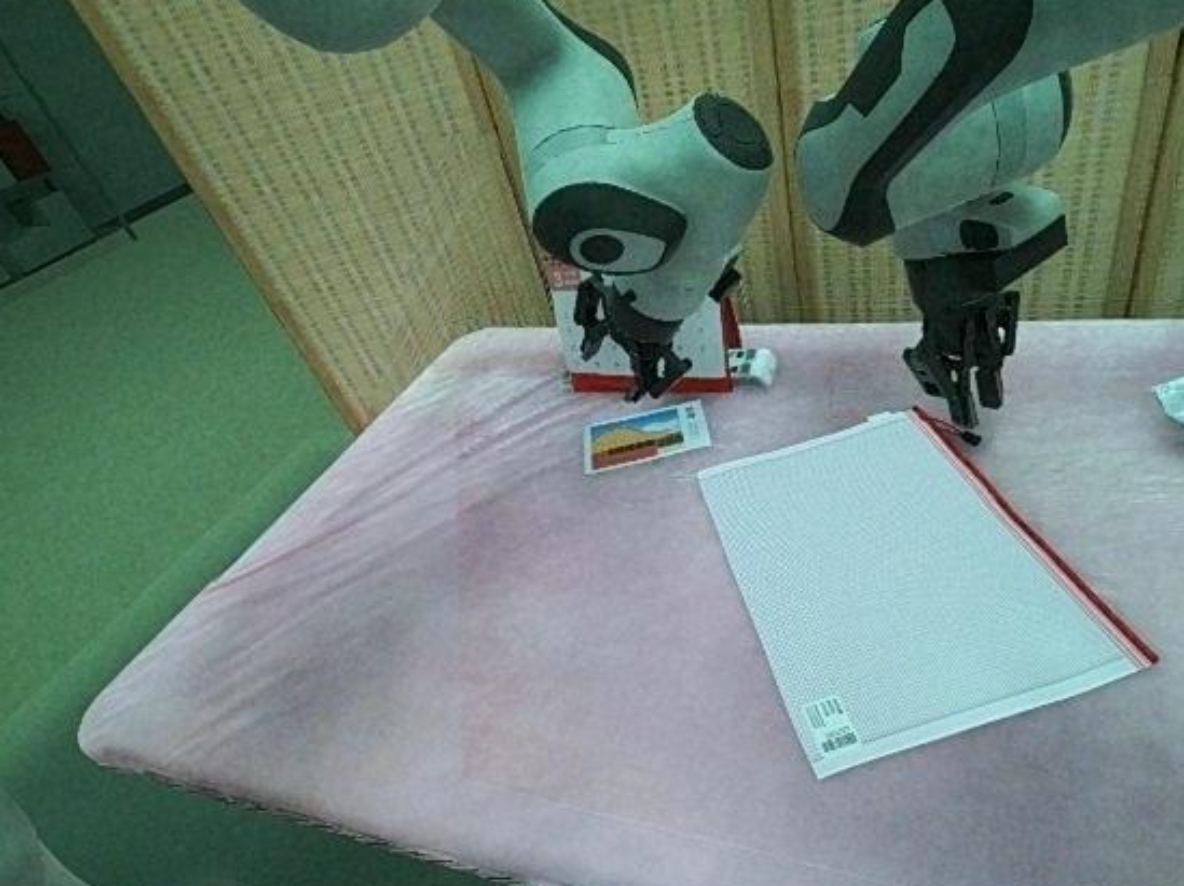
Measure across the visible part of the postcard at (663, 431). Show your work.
Actual span ≈ 14.2 cm
Edges: (584, 450), (707, 422)
Span in the image = √((707 − 584)² + (450 − 422)²) = 126 px
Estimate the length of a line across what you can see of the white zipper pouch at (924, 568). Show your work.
Actual span ≈ 24.8 cm
Edges: (757, 633), (1030, 528)
Span in the image = √((1030 − 757)² + (633 − 528)²) = 292 px
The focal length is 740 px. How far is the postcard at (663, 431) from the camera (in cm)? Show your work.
Depth = focal length × actual span ÷ span in the image = 740 × 14.2 ÷ 126 = 83.4 cm
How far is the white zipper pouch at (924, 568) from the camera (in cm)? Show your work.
Depth = focal length × actual span ÷ span in the image = 740 × 24.8 ÷ 292 = 62.8 cm
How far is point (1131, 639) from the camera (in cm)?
52.2
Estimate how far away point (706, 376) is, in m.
0.841
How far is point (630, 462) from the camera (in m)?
0.800
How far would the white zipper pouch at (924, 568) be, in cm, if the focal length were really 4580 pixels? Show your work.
Depth = focal length × actual span ÷ span in the image = 4580 × 24.8 ÷ 292 = 389.0 cm
